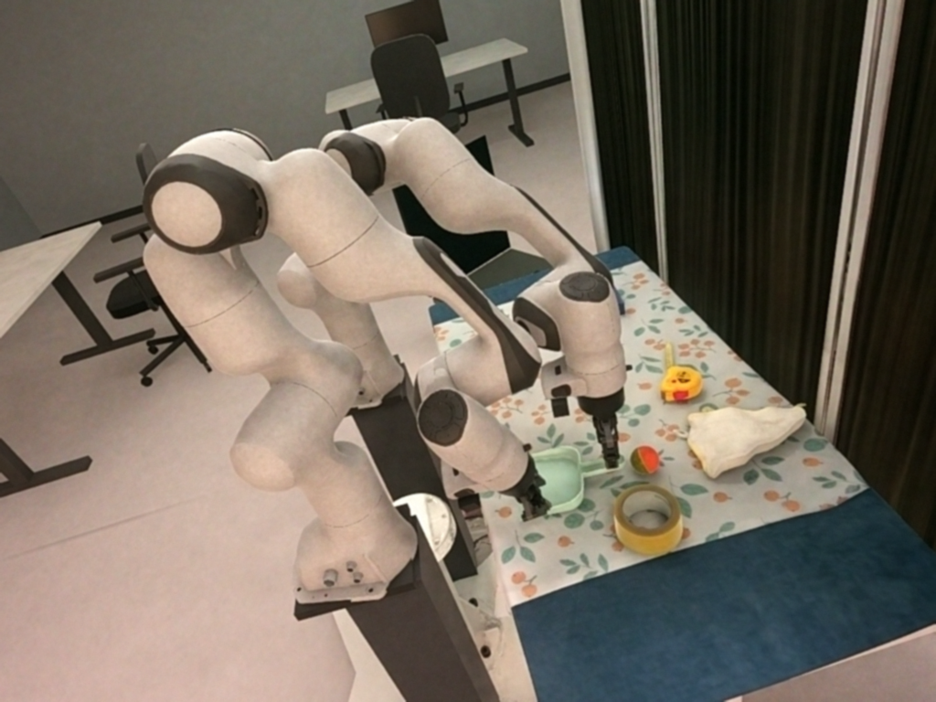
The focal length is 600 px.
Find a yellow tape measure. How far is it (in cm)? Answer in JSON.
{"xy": [680, 381], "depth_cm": 116.6}
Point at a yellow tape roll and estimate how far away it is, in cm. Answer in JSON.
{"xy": [630, 533], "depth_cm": 91.2}
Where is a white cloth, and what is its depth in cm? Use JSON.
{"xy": [728, 432], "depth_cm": 103.7}
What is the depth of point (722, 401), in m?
1.145
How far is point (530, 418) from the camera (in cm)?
123.8
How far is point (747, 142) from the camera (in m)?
1.267
